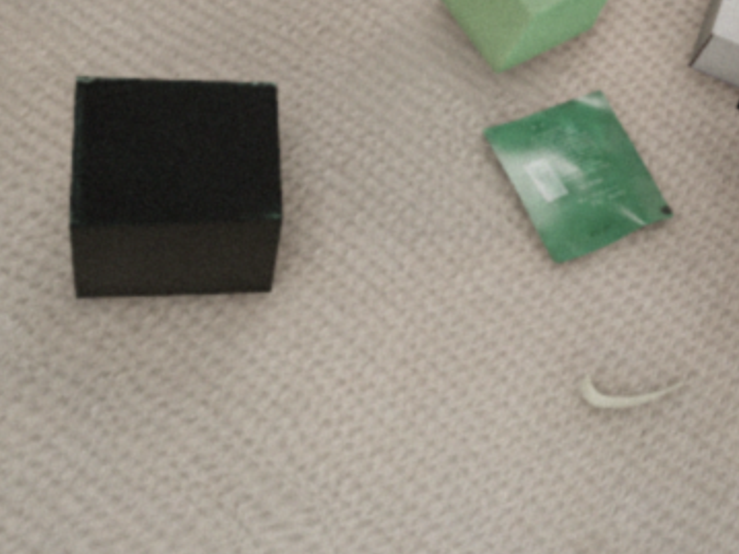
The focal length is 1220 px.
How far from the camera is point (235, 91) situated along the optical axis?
0.621 metres

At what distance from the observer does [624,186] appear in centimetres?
73.2

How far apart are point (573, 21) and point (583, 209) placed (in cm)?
12.1

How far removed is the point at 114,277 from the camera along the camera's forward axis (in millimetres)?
640

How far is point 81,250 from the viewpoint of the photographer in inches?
23.66

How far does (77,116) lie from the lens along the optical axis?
1.965 ft

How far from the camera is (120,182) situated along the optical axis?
23.14 inches

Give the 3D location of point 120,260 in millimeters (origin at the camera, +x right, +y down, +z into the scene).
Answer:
(-126, -8, 619)

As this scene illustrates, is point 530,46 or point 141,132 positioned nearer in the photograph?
point 141,132

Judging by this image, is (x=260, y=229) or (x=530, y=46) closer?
(x=260, y=229)

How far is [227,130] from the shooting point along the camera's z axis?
2.002 ft

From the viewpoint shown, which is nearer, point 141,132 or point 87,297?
point 141,132

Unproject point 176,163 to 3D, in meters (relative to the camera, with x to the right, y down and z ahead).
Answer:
(-0.095, -0.056, 0.597)

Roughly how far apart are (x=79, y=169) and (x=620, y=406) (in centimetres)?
32.2

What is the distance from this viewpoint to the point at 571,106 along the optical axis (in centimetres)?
75.4

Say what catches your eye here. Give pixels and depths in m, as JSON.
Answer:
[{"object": "black box", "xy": [151, 186], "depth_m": 0.589}, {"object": "green packet", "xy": [556, 171], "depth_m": 0.727}]

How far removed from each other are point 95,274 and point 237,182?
0.097m

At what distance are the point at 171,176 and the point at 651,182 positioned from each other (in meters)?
0.307
